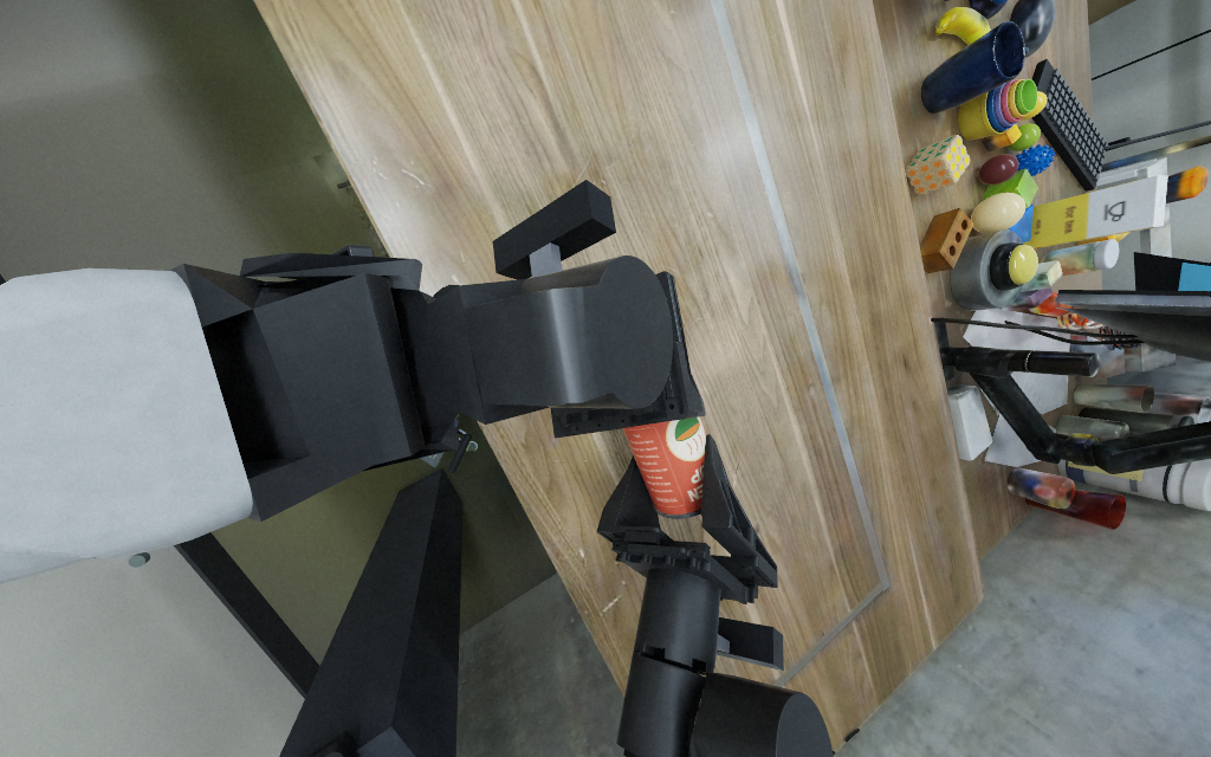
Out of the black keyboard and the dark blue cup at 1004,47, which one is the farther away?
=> black keyboard
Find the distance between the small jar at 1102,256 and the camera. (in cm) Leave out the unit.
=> 75.5
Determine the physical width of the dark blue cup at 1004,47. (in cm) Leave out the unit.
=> 8.1
